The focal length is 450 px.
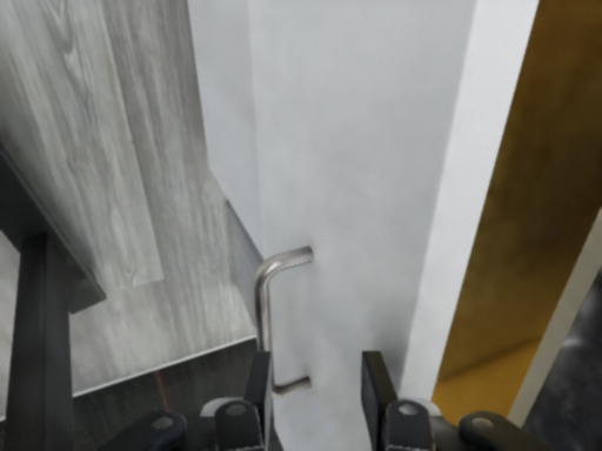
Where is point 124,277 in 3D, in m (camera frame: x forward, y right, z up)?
(1.048, -0.412, -0.122)

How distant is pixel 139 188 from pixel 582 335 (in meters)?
0.91

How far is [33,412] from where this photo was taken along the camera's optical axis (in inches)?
20.31

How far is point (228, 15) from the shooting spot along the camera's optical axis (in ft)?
1.74

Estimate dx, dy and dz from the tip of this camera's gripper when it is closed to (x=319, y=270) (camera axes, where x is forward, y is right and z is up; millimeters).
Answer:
(48, 3, 35)

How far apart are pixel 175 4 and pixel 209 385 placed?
1.06 meters

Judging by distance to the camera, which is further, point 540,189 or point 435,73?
point 540,189

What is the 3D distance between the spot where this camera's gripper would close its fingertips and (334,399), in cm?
8.4

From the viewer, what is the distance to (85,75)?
79.7 cm

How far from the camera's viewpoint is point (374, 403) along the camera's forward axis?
0.14 meters

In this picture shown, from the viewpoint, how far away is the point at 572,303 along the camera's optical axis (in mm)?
208

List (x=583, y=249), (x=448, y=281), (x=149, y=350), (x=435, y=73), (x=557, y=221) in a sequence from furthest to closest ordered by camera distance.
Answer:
1. (x=149, y=350)
2. (x=557, y=221)
3. (x=583, y=249)
4. (x=448, y=281)
5. (x=435, y=73)

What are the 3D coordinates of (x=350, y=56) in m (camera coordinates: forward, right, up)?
(0.146, 0.016, 0.055)

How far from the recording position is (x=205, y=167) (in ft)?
3.23

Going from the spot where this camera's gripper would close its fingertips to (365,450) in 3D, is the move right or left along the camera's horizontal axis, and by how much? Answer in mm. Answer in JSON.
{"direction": "right", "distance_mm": 25}

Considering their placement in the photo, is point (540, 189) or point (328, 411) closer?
point (328, 411)

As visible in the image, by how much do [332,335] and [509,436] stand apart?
117 millimetres

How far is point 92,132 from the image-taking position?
85.1 cm

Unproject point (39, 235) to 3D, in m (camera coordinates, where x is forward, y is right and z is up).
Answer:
(0.807, -0.469, -0.018)

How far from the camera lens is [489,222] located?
32.4cm

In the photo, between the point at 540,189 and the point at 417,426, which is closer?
the point at 417,426

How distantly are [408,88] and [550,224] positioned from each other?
0.29 metres

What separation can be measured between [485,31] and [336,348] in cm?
16.3

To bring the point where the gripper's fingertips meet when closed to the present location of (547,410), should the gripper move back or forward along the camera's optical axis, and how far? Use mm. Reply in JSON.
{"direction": "forward", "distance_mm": 25}

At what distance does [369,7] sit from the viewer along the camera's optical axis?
0.13 metres

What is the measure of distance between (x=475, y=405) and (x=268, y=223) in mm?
266

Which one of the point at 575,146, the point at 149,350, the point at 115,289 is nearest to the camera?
the point at 575,146
